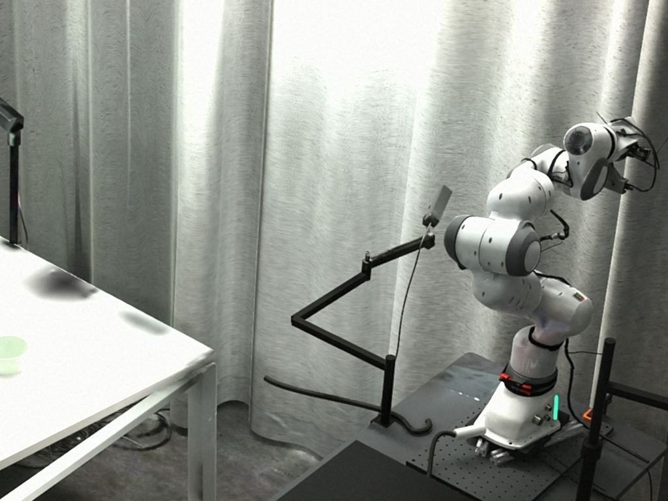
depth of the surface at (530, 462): 4.0 metres
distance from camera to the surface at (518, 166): 3.8 metres
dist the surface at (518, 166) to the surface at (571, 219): 0.7 metres
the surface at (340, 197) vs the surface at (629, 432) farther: The surface at (340, 197)
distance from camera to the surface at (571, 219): 4.5 metres
